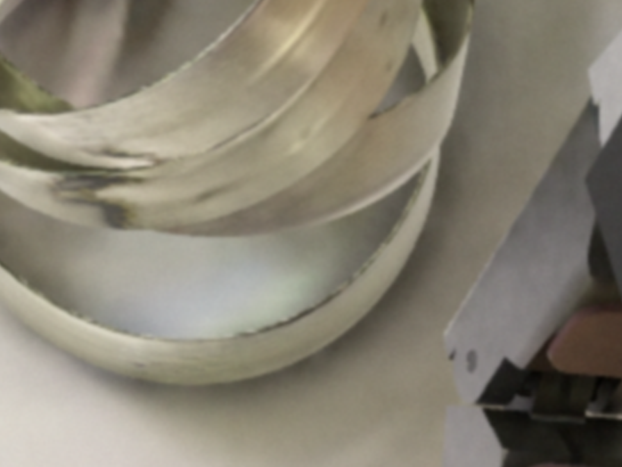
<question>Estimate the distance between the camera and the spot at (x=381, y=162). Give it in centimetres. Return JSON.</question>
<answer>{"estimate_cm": 96.2}</answer>
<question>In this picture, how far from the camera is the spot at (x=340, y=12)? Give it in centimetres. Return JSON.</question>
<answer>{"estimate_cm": 89.8}</answer>
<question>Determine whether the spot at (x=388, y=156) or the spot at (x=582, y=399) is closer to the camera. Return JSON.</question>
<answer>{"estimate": "spot at (x=582, y=399)"}</answer>
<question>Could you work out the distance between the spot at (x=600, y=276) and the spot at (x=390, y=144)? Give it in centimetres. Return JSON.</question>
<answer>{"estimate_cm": 17.4}</answer>
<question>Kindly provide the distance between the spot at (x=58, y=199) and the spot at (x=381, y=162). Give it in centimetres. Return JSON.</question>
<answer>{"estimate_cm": 7.8}</answer>
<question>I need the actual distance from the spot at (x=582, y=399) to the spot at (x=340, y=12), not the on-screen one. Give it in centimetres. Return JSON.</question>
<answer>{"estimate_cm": 11.4}</answer>
